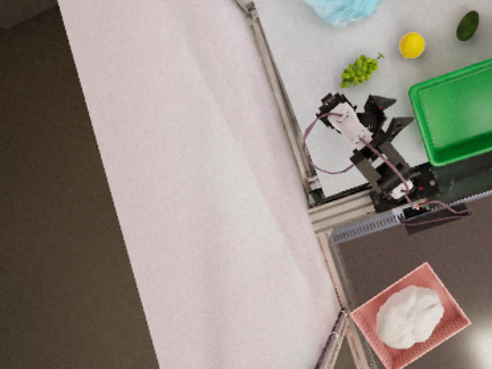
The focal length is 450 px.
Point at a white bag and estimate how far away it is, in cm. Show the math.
Position in the image: (403, 317)
Endpoints: (376, 333), (440, 302)
Size in pixels = sqrt((440 - 376)**2 + (333 - 302)**2) = 71 px
Real size ~ 20.0 cm
Distance from the camera = focal length * real size / size in pixels = 450 * 20.0 / 71 = 126.8 cm
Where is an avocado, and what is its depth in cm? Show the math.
Position in the image: (464, 31)
Endpoints: (460, 40), (476, 10)
Size in pixels = sqrt((476 - 460)**2 + (40 - 10)**2) = 34 px
Real size ~ 10.0 cm
Distance from the camera = focal length * real size / size in pixels = 450 * 10.0 / 34 = 132.4 cm
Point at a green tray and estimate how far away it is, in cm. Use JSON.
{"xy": [486, 124], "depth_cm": 135.0}
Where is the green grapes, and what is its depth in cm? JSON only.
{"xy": [357, 76], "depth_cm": 141.9}
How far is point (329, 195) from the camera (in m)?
1.45
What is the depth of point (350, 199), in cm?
142.9
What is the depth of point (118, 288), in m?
2.42
